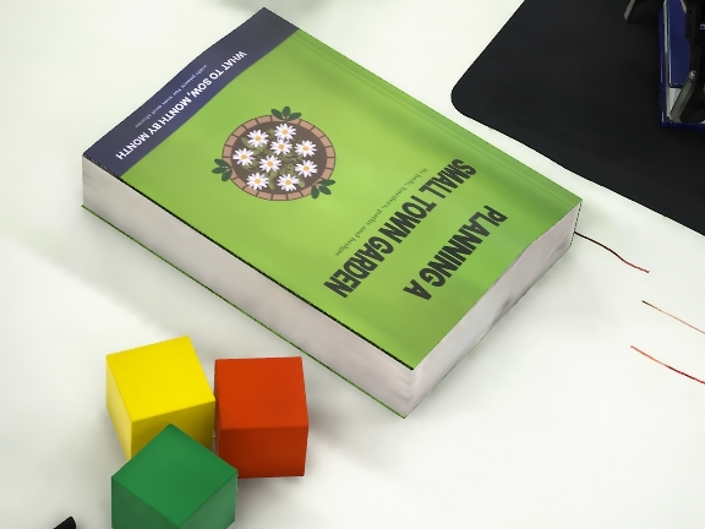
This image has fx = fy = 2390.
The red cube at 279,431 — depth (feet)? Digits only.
4.4
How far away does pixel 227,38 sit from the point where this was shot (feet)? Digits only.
5.0
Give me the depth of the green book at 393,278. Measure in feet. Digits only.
4.6
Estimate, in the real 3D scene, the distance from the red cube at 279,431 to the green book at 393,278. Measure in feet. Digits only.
0.4
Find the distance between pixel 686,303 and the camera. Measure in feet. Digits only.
4.9
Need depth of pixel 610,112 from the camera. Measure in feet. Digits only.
5.2
